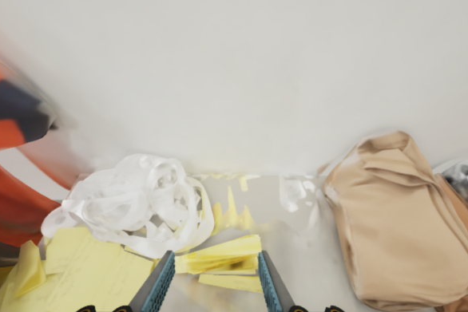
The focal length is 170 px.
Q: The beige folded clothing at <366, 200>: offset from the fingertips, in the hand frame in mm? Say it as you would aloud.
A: Two hundred thirty millimetres right, twenty-eight millimetres up, ninety-six millimetres forward.
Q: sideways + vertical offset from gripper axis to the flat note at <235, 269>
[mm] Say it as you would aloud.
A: Twenty-four millimetres right, seventy-eight millimetres down.
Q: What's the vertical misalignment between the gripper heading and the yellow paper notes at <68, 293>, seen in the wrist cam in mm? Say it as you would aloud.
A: Ninety-six millimetres down.
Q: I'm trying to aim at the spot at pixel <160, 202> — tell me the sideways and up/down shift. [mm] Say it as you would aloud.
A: One hundred six millimetres left, seventeen millimetres up.
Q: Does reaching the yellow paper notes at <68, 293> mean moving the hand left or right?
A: Left.
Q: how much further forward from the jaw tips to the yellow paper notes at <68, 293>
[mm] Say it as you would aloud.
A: Fifty-six millimetres.
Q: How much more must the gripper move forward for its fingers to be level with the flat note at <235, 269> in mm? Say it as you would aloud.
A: Eighty-two millimetres.
